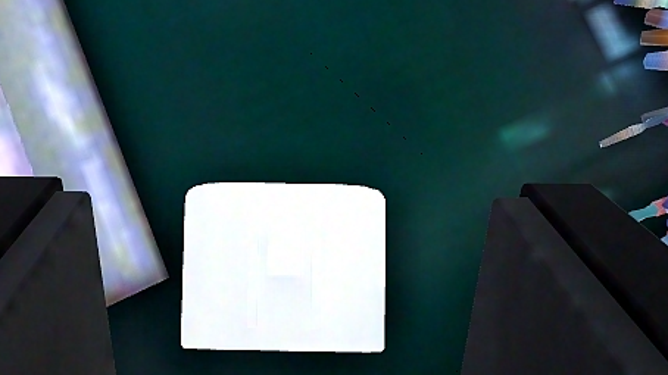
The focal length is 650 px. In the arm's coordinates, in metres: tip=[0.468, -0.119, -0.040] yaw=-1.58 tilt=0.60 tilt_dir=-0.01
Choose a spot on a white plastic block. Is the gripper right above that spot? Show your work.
White plastic block: at (306, 259)
Spot straight below the gripper: (285, 316)
Offset right in the picture ~ 0.003 m
Offset up in the picture ~ 0.008 m
Picture right, in the arm's axes = (cos(yaw), sin(yaw)) = (cos(-1.58), sin(-1.58)) = (-0.009, -1.000)
Picture up, in the arm's axes = (-sin(yaw), cos(yaw)) = (1.000, -0.009)
Move = offset right * picture right + offset up * picture up = 0.003 * (-0.009, -1.000) + 0.008 * (1.000, -0.009) = (0.008, -0.003) m
Target = tip + move = (0.468, -0.119) + (0.008, -0.003) = (0.476, -0.122) m
Length of the move = sqrt(0.008**2 + (-0.003)**2) = 0.009 m
Lined up (within 0.02 m)? 0.009 < 0.02, so yes
